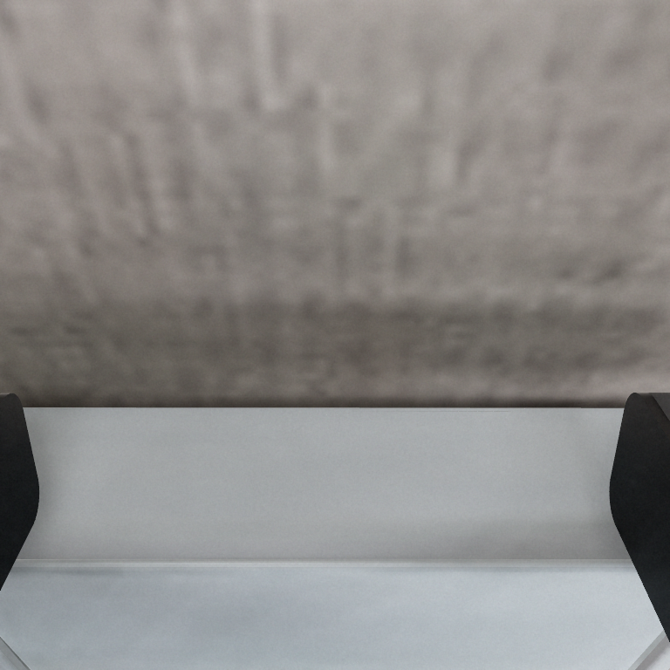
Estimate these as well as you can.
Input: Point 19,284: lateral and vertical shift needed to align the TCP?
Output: Left: 4.7 cm; up: 1.8 cm
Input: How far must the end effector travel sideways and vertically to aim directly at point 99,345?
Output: Left: 3.8 cm; up: 0.4 cm
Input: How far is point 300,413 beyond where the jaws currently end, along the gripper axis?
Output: Approx. 2.0 cm
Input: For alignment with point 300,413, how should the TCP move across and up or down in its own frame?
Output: Left: 0.5 cm; down: 1.1 cm
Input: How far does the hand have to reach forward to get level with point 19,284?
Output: Approx. 1.2 cm
